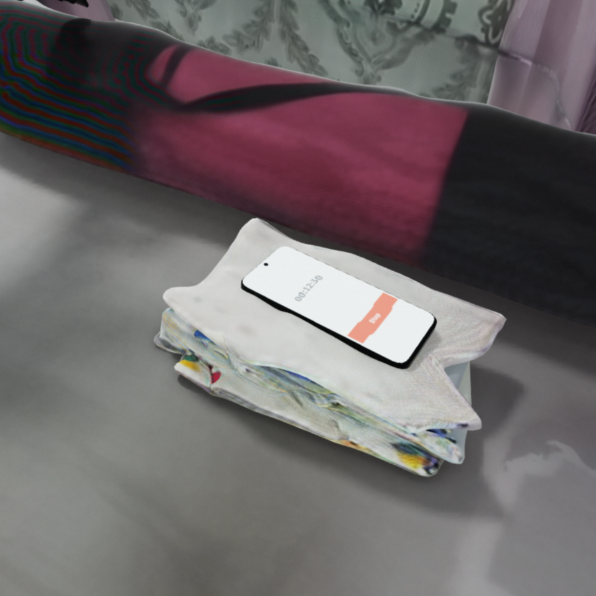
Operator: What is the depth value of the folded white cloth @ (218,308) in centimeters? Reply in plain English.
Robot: Somewhere near 49.5 cm.
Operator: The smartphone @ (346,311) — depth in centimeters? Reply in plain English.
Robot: Around 48.7 cm.
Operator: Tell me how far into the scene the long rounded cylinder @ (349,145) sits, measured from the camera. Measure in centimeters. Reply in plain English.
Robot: The depth is 56.8 cm.
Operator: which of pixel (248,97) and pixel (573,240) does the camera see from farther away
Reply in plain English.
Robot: It would be pixel (248,97).
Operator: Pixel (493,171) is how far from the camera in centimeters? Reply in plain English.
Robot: About 54.2 cm from the camera.
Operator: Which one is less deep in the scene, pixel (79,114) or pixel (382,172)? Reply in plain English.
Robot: pixel (382,172)
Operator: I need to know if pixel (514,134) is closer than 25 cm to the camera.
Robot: nope
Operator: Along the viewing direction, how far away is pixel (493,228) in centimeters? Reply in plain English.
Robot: Approximately 54.6 cm.
